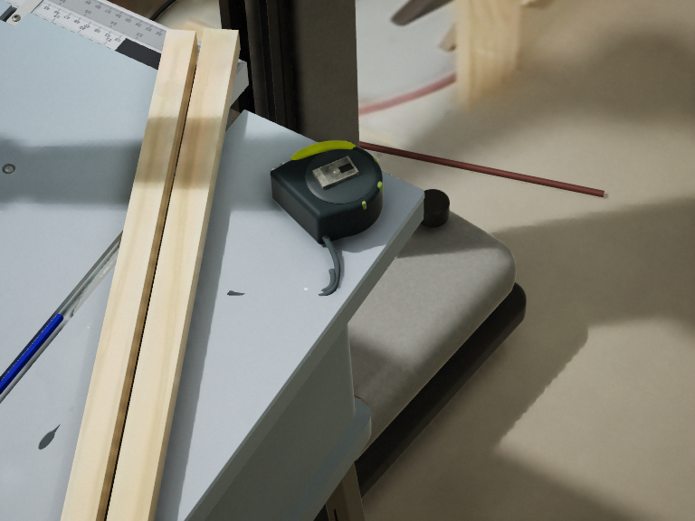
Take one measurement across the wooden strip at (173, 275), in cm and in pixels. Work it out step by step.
Physical size ≈ 3.2 cm
Edges: (155, 272), (197, 280)
Size in the image = √((197 - 155)² + (280 - 272)²) = 43 px
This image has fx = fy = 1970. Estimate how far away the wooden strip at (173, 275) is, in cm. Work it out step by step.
Depth = focal length × physical size / size in the image = 1970 × 3.2 / 43 = 146.6 cm
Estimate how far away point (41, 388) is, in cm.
139.2
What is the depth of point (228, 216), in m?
1.48
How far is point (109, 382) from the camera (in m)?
1.36
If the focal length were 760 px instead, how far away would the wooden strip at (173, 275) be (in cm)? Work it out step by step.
Depth = focal length × physical size / size in the image = 760 × 3.2 / 43 = 56.6 cm
